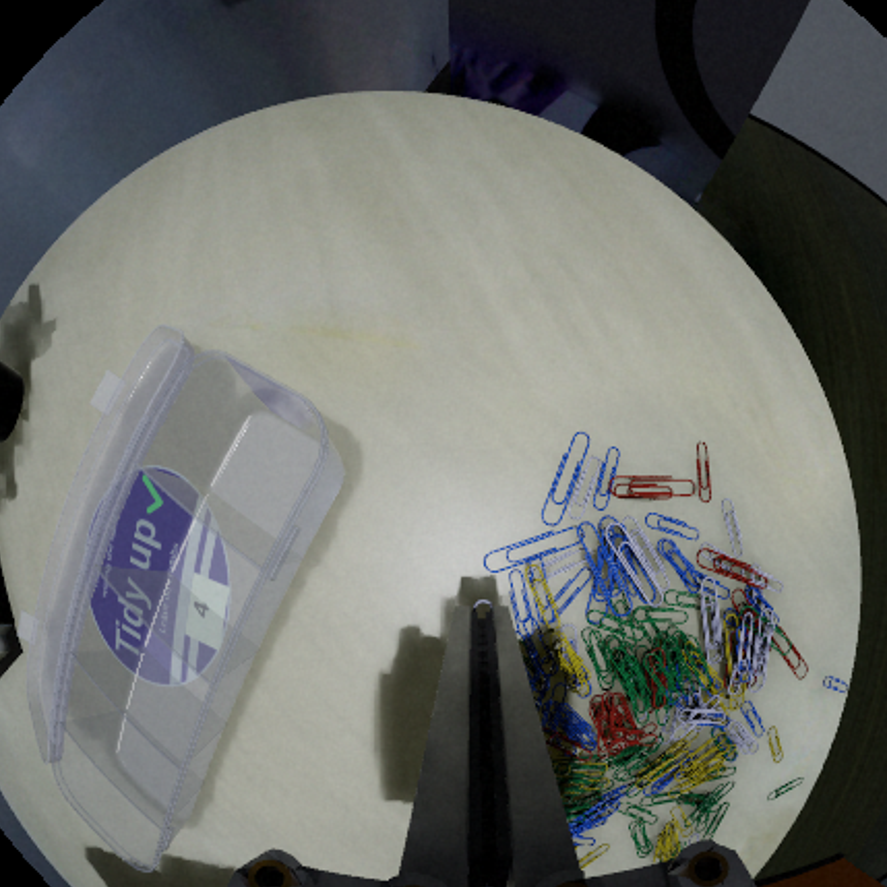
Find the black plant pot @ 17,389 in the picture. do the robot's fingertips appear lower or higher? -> Lower
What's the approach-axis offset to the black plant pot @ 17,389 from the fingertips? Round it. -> 10 centimeters
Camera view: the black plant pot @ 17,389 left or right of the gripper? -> Left
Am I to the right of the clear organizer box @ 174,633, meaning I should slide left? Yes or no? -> Yes
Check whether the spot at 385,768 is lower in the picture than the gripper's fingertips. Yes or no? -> Yes
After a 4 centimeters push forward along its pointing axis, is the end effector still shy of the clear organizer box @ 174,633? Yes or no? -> No
